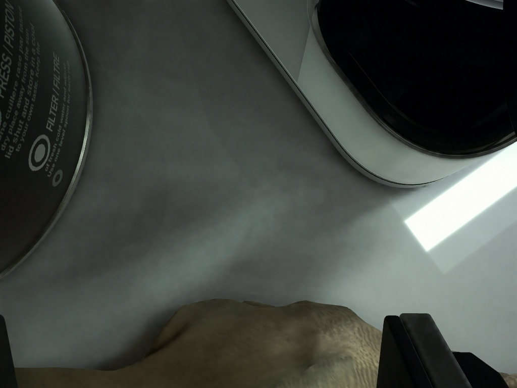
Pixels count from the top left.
If you want to line up with the point at (69, 155), is it a left or a right move? Tell me briefly.

Left, judging by the image.

quick check: the point at (30, 244) left or right of the tool tip
Answer in a sentence.

For the point at (30, 244), it's left.

how far do I still have to push forward to be even with the point at (30, 244)
No need to be exact. Tell me briefly.

About 9 cm.

If the end effector travels 20 cm straight along where it's pointed, does it stop short of the point at (69, 155)? Write 1 for yes and 0 for no.

0

